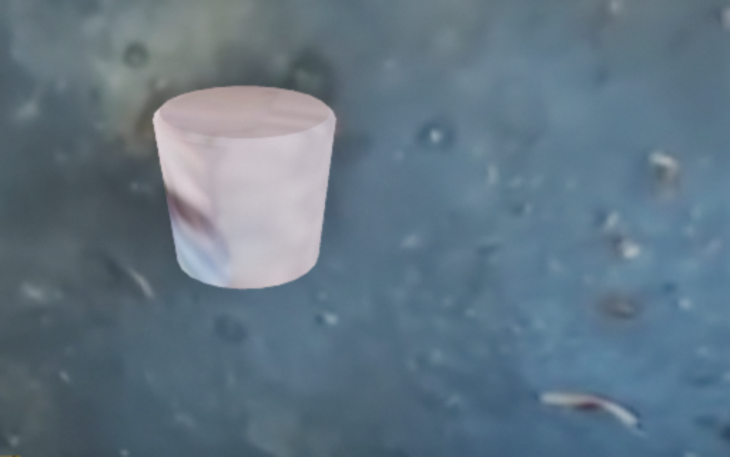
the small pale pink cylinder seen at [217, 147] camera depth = 25.4 centimetres.
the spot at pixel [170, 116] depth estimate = 27.0 centimetres.
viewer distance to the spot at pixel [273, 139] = 25.7 centimetres.
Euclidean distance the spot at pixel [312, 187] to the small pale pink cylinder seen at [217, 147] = 3.6 centimetres.
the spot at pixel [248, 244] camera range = 27.2 centimetres.
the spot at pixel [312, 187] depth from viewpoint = 27.5 centimetres.
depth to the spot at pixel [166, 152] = 26.7 centimetres.
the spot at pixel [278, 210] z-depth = 26.9 centimetres.
